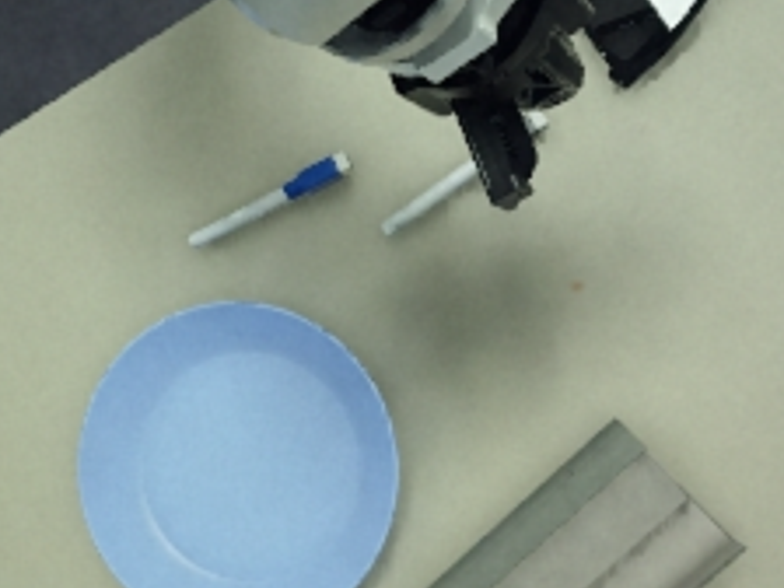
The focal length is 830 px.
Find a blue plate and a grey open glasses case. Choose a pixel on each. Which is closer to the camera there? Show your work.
Blue plate: pixel (180, 505), depth ≈ 49.2 cm
Grey open glasses case: pixel (561, 530), depth ≈ 42.7 cm
Depths: 42.7 < 49.2
Closer: grey open glasses case
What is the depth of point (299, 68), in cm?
48.0
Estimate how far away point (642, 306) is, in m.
0.444
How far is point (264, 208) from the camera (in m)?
0.474
